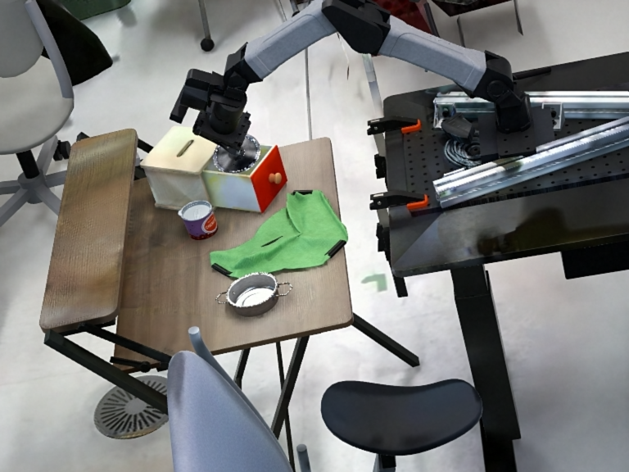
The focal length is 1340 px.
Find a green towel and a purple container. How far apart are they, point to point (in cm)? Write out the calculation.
Green towel: at (285, 237), depth ≈ 259.9 cm
Purple container: at (201, 227), depth ≈ 266.8 cm
Gap across the image ≈ 16.9 cm
Depth gap = 266.8 - 259.9 = 6.9 cm
Total distance = √(gap across the image² + depth gap²) = √(16.9² + 6.9²) = 18.3 cm
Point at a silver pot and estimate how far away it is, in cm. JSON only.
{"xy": [251, 287], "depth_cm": 252.0}
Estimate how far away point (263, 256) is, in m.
2.572
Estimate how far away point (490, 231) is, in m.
2.386
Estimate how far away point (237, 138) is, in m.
2.610
